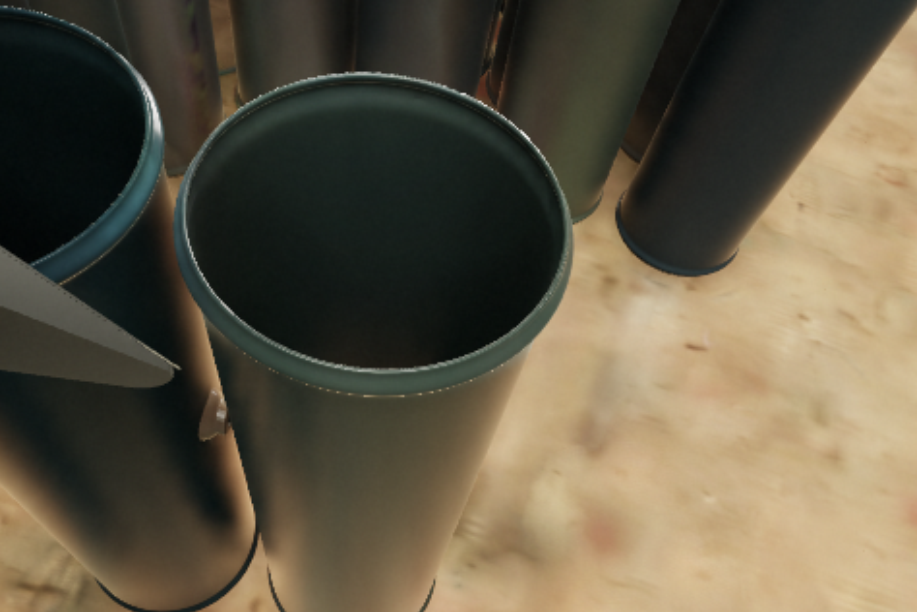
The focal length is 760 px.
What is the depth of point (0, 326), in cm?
9.0
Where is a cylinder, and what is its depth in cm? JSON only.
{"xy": [416, 198], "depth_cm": 21.9}
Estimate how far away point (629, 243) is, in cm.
51.8
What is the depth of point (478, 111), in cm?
18.6
